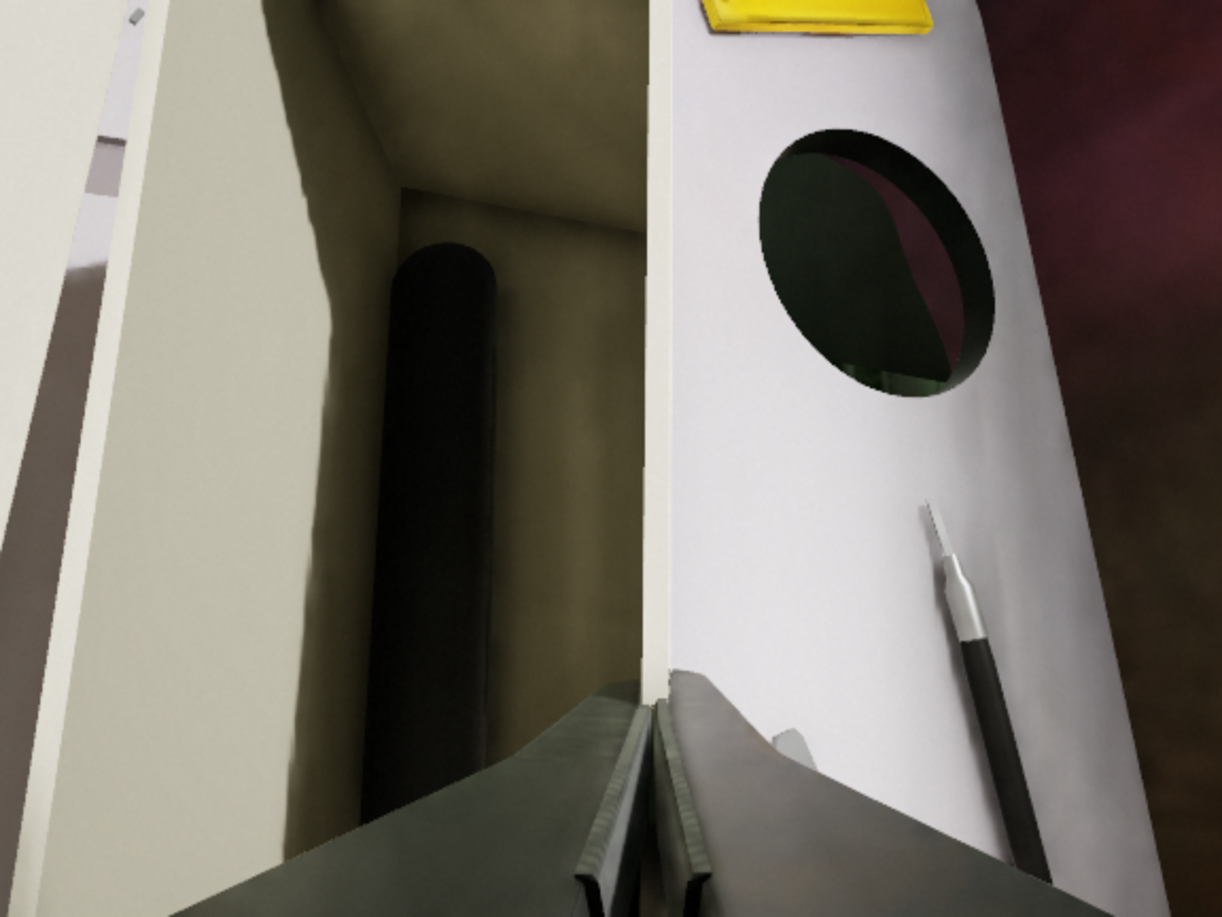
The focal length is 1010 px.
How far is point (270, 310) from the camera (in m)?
0.14
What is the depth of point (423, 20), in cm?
16.6
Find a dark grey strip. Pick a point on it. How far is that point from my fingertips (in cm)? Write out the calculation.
Where the fingertips would meet: pixel (655, 724), depth ≈ 10.9 cm
Dark grey strip: pixel (425, 673), depth ≈ 18.5 cm
Forward = object depth - fingertip depth = 18.5 - 10.9 = 7.6 cm
Right of the fingertips ≈ -4.3 cm
Down from the fingertips ≈ 1.1 cm
Total distance = sqrt(forward^2 + right^2 + down^2) = sqrt(7.6^2 + (-4.3)^2 + 1.1^2) = 8.8 cm
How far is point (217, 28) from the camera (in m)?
0.13
